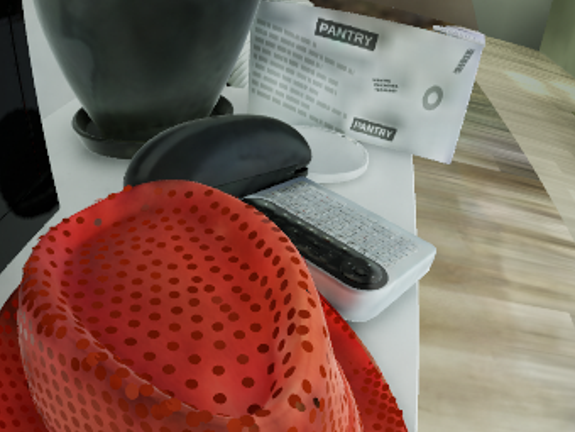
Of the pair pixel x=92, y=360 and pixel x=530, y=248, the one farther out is pixel x=530, y=248.
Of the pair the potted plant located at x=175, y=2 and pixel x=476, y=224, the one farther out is pixel x=476, y=224.
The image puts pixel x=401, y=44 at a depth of 47.5 centimetres.
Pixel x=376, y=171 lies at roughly 48.5 centimetres from the camera.
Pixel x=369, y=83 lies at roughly 50.8 centimetres from the camera.
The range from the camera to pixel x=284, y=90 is 54.2 centimetres.
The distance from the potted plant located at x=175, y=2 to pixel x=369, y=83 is 22.9 centimetres.
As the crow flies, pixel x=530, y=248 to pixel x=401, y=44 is 129.5 centimetres.
